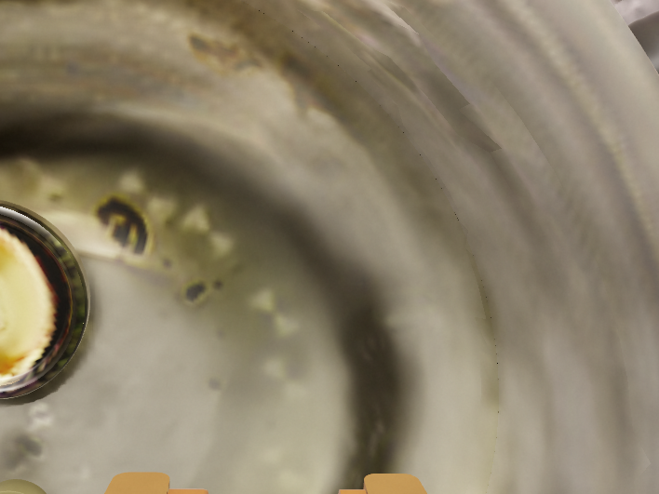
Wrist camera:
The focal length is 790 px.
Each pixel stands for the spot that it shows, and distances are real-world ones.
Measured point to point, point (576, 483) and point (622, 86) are 0.044 meters apart.
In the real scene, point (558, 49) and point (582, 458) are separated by 0.044 meters, point to point.
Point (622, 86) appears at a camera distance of 0.063 meters.
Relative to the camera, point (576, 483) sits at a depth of 0.085 meters.
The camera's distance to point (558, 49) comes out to 0.063 meters.
